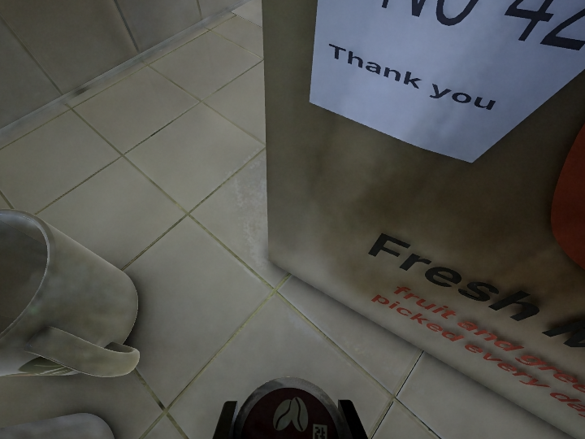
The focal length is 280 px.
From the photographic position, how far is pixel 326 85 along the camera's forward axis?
0.092 m

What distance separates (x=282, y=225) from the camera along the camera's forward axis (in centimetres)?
18.4

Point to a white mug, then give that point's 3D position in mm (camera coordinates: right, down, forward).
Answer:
[42,322], at (-124, 51, 133)

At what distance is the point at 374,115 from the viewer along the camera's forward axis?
8.9 cm

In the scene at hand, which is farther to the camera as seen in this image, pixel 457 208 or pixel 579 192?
pixel 457 208

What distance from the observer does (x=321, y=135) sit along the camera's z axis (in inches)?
4.37

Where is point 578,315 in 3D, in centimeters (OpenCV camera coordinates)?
(11.7, 3.9, 12.2)

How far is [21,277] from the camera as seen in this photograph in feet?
0.632

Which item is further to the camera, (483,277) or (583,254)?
(483,277)

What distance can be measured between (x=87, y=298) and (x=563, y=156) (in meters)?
0.218

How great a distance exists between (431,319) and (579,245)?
0.321ft

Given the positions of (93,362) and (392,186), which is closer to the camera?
(392,186)

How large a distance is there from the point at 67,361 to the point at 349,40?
18.0 cm

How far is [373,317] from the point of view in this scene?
0.217m

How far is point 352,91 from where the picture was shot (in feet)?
0.289

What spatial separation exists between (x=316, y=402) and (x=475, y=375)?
0.141 m

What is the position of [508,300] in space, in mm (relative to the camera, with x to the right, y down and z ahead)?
(95, 36, 130)

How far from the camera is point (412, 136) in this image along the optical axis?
8.8cm
